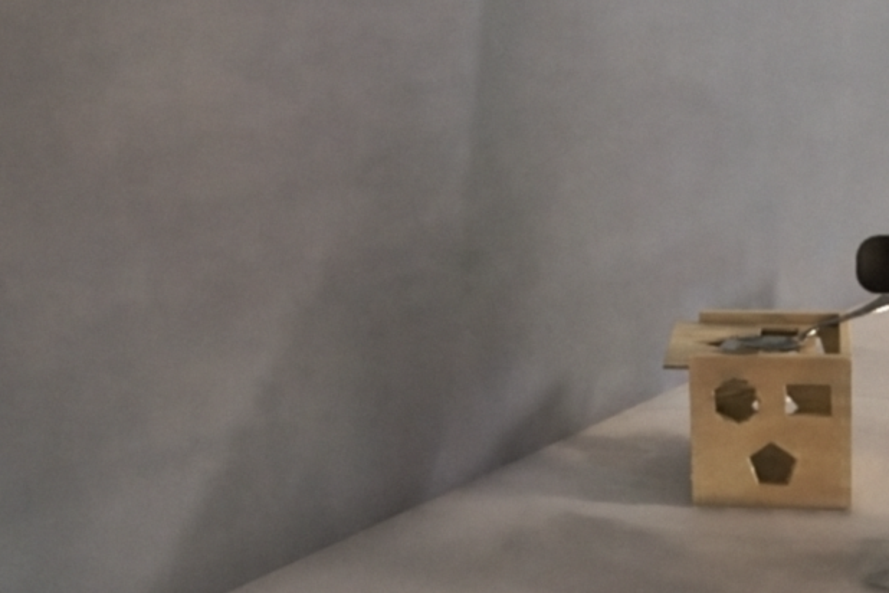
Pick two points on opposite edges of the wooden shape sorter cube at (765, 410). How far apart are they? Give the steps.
Actual size ≈ 13.8 cm
Edge pixels: (690, 410), (851, 410)
Apparent size = 851 − 690 = 161 px
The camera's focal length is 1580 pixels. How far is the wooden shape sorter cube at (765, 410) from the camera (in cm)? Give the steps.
Distance = focal length × actual size / apparent size = 1580 × 13.8 / 161 = 135.4 cm
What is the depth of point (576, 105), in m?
1.531
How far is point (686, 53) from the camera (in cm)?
165.0
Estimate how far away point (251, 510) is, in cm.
129.9
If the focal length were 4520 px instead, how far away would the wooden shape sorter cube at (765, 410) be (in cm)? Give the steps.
Distance = focal length × actual size / apparent size = 4520 × 13.8 / 161 = 387.4 cm
